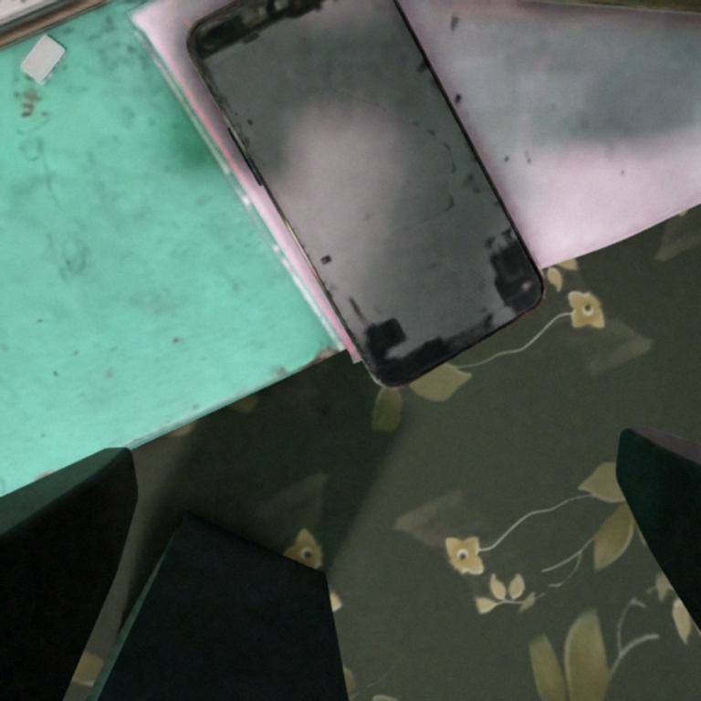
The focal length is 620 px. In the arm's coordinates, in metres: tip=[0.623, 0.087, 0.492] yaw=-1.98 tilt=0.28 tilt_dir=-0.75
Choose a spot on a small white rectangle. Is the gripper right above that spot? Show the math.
Small white rectangle: pixel (50, 53)
Going straight down, the gripper lands at: (298, 343)
Error right in the picture ≈ -0.095 m
Error up in the picture ≈ 0.123 m
Picture right, in the arm's axes = (cos(yaw), sin(yaw)) = (cos(-1.98), sin(-1.98)) = (-0.398, -0.917)
Picture up, in the arm's axes = (-sin(yaw), cos(yaw)) = (0.917, -0.398)
Move = error right · picture right + error up · picture up = -0.095 · (-0.398, -0.917) + 0.123 · (0.917, -0.398) = (0.151, 0.038) m
New position = tip + move = (0.623, 0.087) + (0.151, 0.038) = (0.774, 0.125) m
Length of the move = √(0.151² + 0.038²) = 0.156 m
Lined up (within 0.02 m)? 0.156 ≥ 0.02, so no
